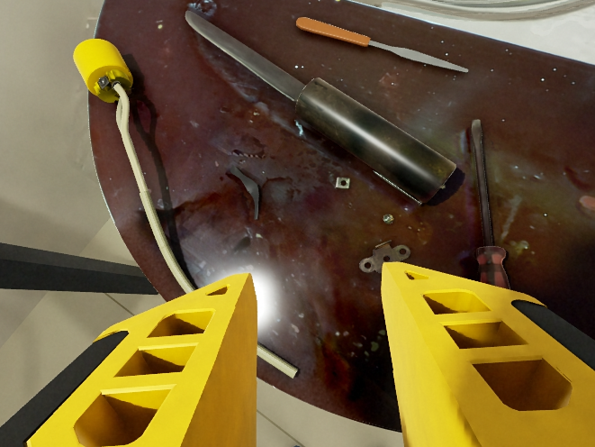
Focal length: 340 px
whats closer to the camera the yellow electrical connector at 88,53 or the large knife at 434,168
The large knife

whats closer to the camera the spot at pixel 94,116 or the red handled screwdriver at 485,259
The red handled screwdriver at 485,259

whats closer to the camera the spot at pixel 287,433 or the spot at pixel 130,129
The spot at pixel 130,129

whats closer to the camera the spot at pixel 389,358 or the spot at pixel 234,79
The spot at pixel 389,358

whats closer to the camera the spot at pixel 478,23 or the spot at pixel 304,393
The spot at pixel 304,393

